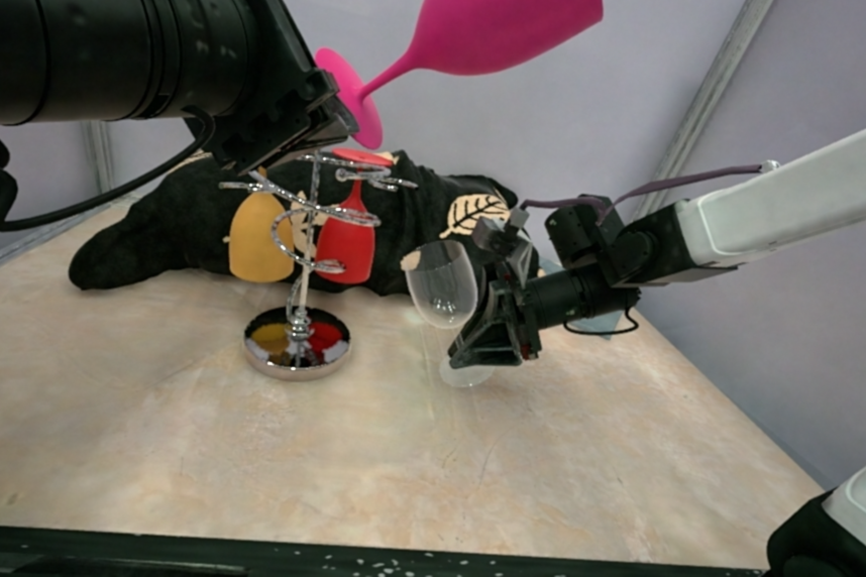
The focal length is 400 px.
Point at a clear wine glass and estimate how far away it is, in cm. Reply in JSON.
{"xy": [441, 268], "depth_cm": 38.5}
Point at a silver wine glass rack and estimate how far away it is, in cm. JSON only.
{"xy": [276, 343], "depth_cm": 50.0}
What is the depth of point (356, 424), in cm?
44.6
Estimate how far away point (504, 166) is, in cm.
88.9
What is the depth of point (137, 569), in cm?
29.3
